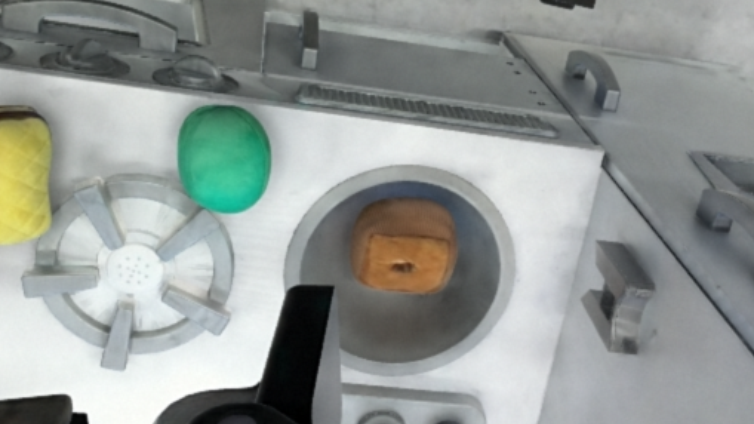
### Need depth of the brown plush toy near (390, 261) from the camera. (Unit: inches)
~30.0in

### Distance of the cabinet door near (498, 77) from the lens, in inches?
~35.8in

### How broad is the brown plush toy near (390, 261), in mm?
~79mm

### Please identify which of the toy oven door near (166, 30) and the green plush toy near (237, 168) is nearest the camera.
The green plush toy

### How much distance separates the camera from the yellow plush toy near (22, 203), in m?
~0.661m

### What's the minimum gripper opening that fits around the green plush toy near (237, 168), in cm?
~5.7cm

